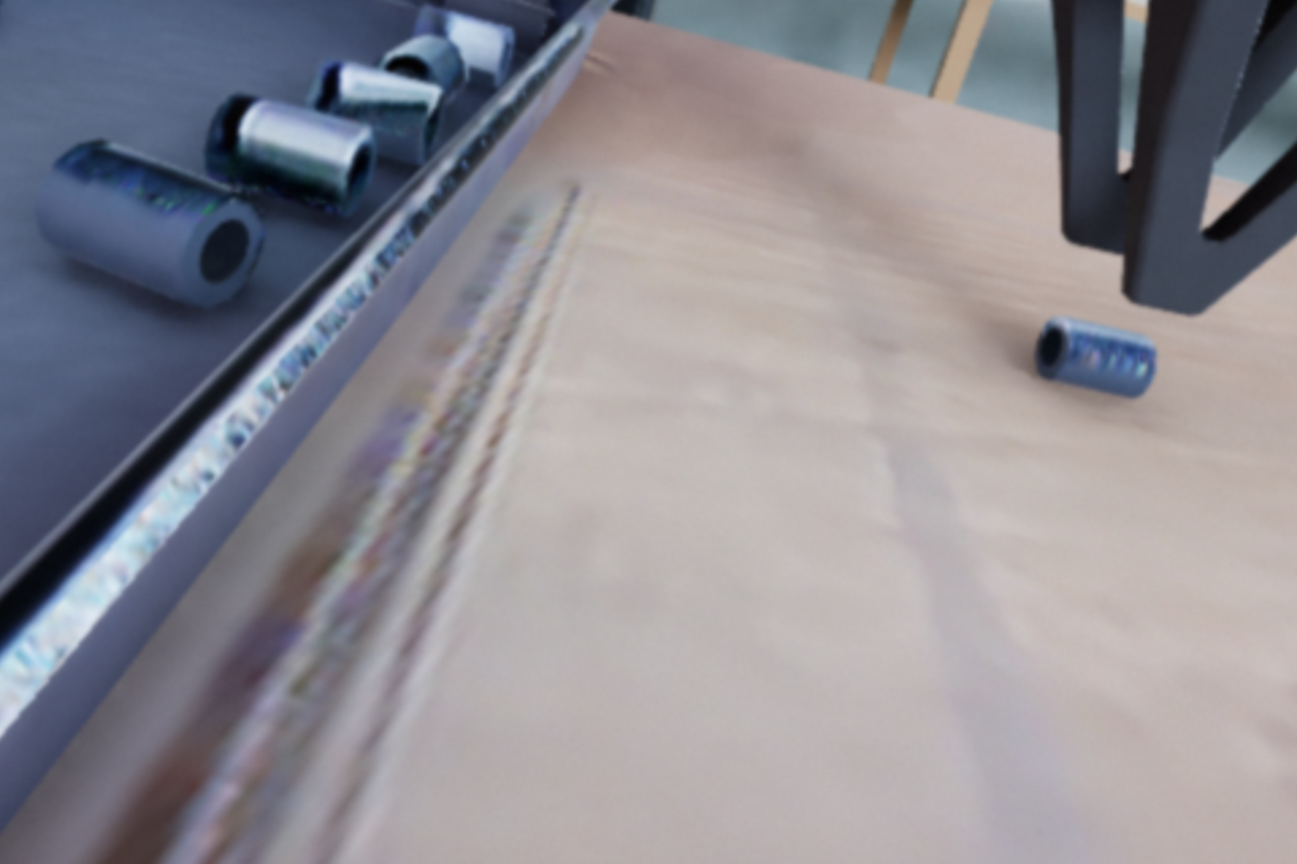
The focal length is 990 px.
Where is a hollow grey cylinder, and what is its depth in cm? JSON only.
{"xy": [144, 201], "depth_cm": 12.3}
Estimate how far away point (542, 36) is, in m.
0.299
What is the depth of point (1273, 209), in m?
0.160
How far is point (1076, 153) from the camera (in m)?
0.187
